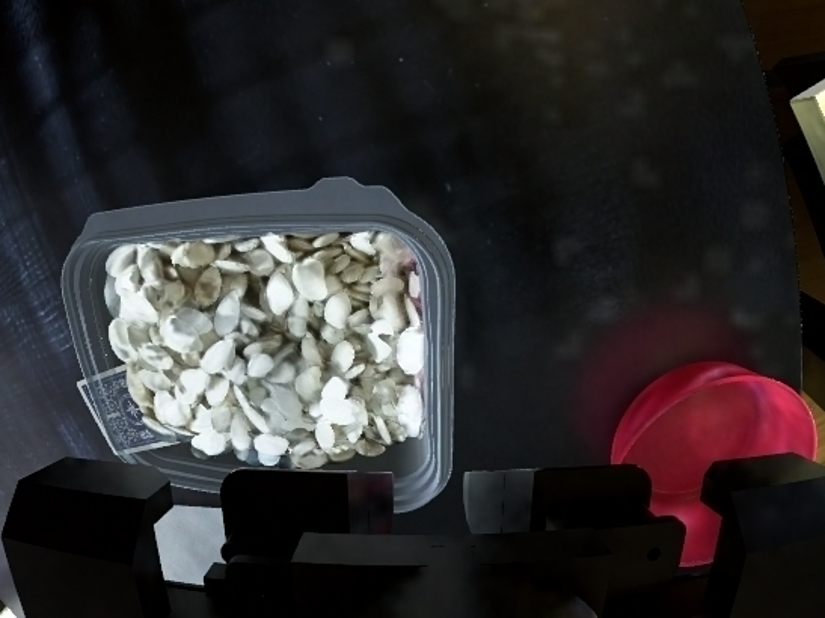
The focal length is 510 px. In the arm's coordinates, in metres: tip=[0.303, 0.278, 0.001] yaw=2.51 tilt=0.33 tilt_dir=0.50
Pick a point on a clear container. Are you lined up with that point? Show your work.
Clear container: pixel (112, 397)
Going straight down, the gripper lands at: (438, 432)
Gap right in the image ≈ -0.168 m
Gap up in the image ≈ -0.003 m
Image right, in the arm's axes = (cos(yaw), sin(yaw)) = (cos(2.51), sin(2.51)) = (-0.807, 0.590)
Image up, in the arm's axes = (-sin(yaw), cos(yaw)) = (-0.590, -0.807)
Move = gap right × image right + gap up × image up = -0.168 × (-0.807, 0.590) + (-0.003) × (-0.590, -0.807) = (0.137, -0.097) m
New position = tip + move = (0.303, 0.278) + (0.137, -0.097) = (0.440, 0.181) m
Length of the move = √(0.137² + (-0.097)²) = 0.168 m
Lined up (within 0.02 m)? 0.168 ≥ 0.02, so no
